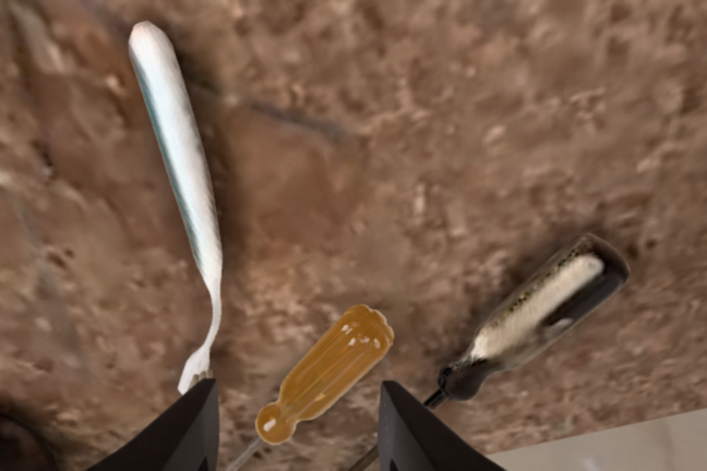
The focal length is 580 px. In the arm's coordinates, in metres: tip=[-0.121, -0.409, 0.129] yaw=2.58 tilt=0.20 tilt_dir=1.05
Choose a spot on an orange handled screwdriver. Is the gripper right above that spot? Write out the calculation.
Orange handled screwdriver: at (328, 383)
Going straight down, the gripper lands at: (298, 229)
Offset right in the picture ≈ 0.010 m
Offset up in the picture ≈ -0.044 m
Picture right, in the arm's axes = (cos(yaw), sin(yaw)) = (cos(2.58), sin(2.58)) = (-0.846, 0.533)
Picture up, in the arm's axes = (-sin(yaw), cos(yaw)) = (-0.533, -0.846)
Move = offset right × picture right + offset up × picture up = 0.010 × (-0.846, 0.533) + (-0.044) × (-0.533, -0.846) = (0.015, 0.043) m
Goal = tip + move = (-0.121, -0.409) + (0.015, 0.043) = (-0.106, -0.366) m
Length of the move = √(0.015² + 0.043²) = 0.046 m
Lined up (within 0.02 m)? 0.046 ≥ 0.02, so no
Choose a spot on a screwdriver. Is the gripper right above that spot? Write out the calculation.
Screwdriver: at (585, 280)
Going straight down, the gripper lands at: (298, 229)
Offset right in the picture ≈ 0.076 m
Offset up in the picture ≈ -0.004 m
Picture right, in the arm's axes = (cos(yaw), sin(yaw)) = (cos(2.58), sin(2.58)) = (-0.846, 0.533)
Picture up, in the arm's axes = (-sin(yaw), cos(yaw)) = (-0.533, -0.846)
Move = offset right × picture right + offset up × picture up = 0.076 × (-0.846, 0.533) + (-0.004) × (-0.533, -0.846) = (-0.062, 0.044) m
Goal = tip + move = (-0.121, -0.409) + (-0.062, 0.044) = (-0.183, -0.365) m
Length of the move = √((-0.062)² + 0.044²) = 0.076 m
Lined up (within 0.02 m)? 0.076 ≥ 0.02, so no
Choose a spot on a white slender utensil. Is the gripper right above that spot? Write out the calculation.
White slender utensil: at (174, 134)
Going straight down, the gripper lands at: (298, 229)
Offset right in the picture ≈ -0.030 m
Offset up in the picture ≈ 0.032 m
Picture right, in the arm's axes = (cos(yaw), sin(yaw)) = (cos(2.58), sin(2.58)) = (-0.846, 0.533)
Picture up, in the arm's axes = (-sin(yaw), cos(yaw)) = (-0.533, -0.846)
Move = offset right × picture right + offset up × picture up = -0.030 × (-0.846, 0.533) + 0.032 × (-0.533, -0.846) = (0.008, -0.043) m
Goal = tip + move = (-0.121, -0.409) + (0.008, -0.043) = (-0.113, -0.452) m
Length of the move = √(0.008² + (-0.043)²) = 0.044 m
Lined up (within 0.02 m)? 0.044 ≥ 0.02, so no
